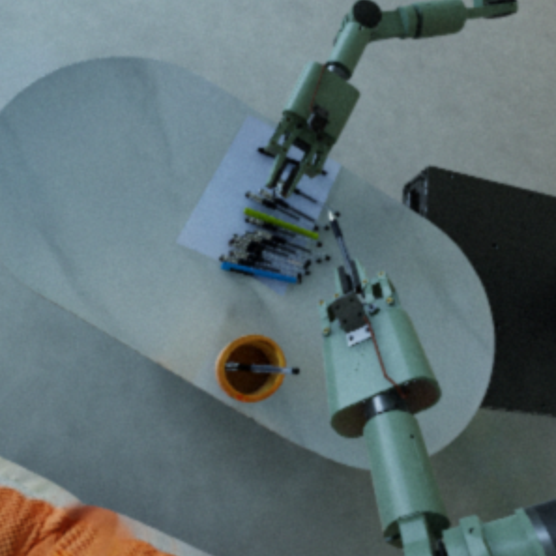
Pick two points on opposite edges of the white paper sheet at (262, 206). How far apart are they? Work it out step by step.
Actual size ~ 18.6 cm
Edges: (212, 178), (300, 228)
Apparent size = sqrt((300 - 212)**2 + (228 - 178)**2) = 101 px
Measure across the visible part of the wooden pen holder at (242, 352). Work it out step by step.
Actual size ~ 9.3 cm
Edges: (250, 335), (250, 402)
Apparent size = 402 - 335 = 67 px
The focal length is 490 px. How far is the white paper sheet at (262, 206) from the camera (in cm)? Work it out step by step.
Distance = focal length * actual size / apparent size = 490 * 18.6 / 101 = 90.2 cm
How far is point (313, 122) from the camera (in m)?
0.708
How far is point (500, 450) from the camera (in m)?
1.389
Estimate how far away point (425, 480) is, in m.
0.344
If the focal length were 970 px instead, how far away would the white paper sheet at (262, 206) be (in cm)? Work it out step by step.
Distance = focal length * actual size / apparent size = 970 * 18.6 / 101 = 178.6 cm
